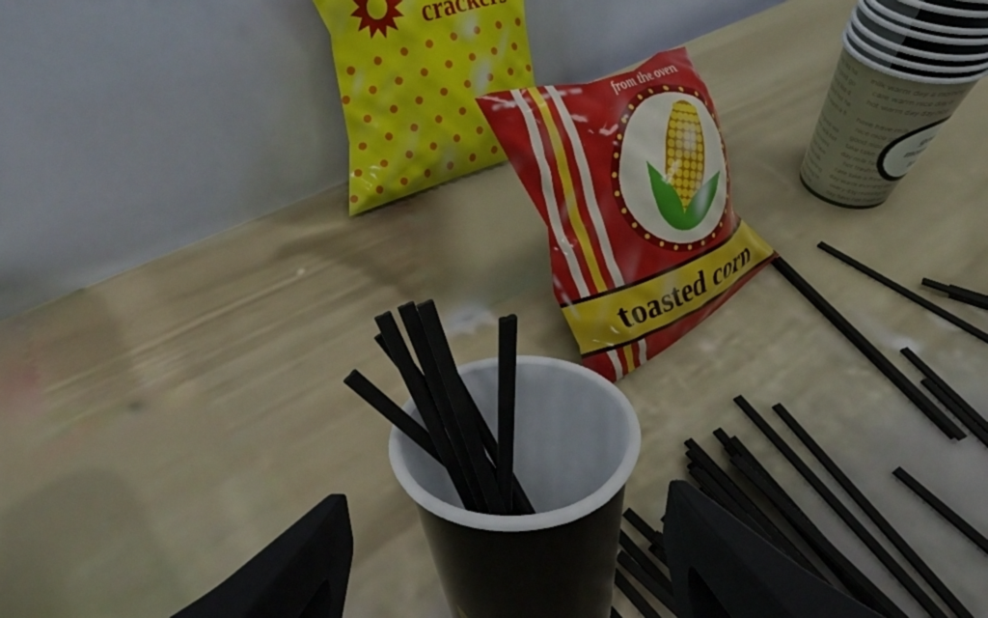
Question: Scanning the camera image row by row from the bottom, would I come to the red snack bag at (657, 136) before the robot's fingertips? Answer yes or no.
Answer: No

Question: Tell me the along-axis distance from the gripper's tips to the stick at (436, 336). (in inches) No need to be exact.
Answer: 2 in

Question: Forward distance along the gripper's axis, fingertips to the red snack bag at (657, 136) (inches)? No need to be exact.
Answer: 7 in

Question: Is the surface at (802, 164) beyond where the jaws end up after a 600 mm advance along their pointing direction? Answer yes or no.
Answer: No

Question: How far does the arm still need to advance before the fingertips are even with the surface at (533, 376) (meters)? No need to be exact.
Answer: 0.08 m

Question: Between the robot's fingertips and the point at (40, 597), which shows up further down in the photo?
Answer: The point at (40, 597)

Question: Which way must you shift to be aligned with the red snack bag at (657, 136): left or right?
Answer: Right

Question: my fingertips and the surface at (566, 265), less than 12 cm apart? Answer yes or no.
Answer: No

